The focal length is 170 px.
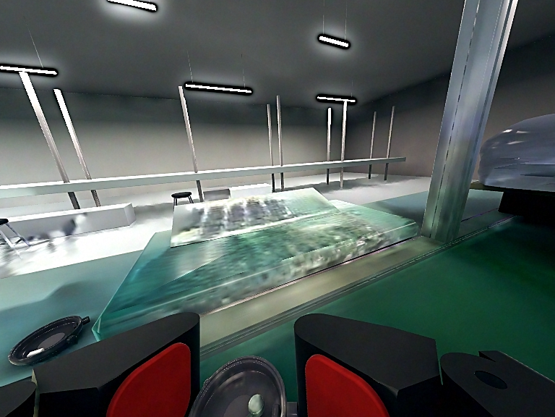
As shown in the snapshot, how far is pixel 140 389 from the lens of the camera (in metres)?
0.062

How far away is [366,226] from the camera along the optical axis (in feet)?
1.031

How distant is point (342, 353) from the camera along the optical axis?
0.208 ft

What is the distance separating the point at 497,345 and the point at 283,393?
8.11 inches

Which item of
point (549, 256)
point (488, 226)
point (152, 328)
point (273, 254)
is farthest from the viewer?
point (488, 226)

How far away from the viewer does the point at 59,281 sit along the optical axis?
27.3cm

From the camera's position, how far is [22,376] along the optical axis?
5.80 inches

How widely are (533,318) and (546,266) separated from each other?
0.147m

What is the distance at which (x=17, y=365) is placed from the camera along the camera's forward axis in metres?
0.152

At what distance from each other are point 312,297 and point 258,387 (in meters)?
0.123

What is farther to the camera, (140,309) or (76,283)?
(76,283)

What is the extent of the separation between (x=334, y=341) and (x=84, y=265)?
456 millimetres

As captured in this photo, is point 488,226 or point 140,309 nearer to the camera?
point 140,309

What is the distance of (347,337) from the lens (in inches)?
2.86

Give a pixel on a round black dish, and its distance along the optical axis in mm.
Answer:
(22, 355), 160 mm

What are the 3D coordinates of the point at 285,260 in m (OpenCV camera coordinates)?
(0.010, 0.069, 0.227)

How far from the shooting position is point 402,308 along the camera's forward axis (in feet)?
0.625

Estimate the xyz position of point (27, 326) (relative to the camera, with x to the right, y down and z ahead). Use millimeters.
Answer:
(-288, 135, 196)

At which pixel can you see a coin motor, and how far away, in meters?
(256, 404), 0.082 meters
